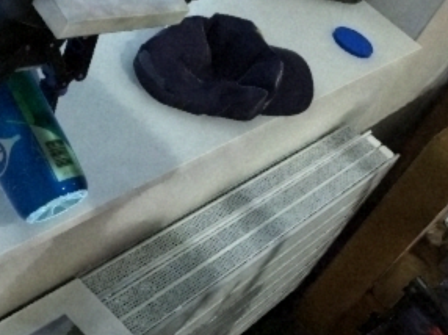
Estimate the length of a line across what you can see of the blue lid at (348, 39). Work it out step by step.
True size ~ 7.6 cm
Edges: (335, 30), (371, 54)
Size in pixels = sqrt((371 - 335)**2 + (54 - 30)**2) = 43 px
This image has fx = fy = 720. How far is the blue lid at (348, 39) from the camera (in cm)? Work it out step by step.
Depth = focal length * true size / size in pixels = 720 * 7.6 / 43 = 127.3 cm
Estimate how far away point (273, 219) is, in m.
1.14
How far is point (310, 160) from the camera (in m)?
1.30
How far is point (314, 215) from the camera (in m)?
1.19
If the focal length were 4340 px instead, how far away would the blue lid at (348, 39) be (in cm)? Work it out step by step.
Depth = focal length * true size / size in pixels = 4340 * 7.6 / 43 = 767.1 cm
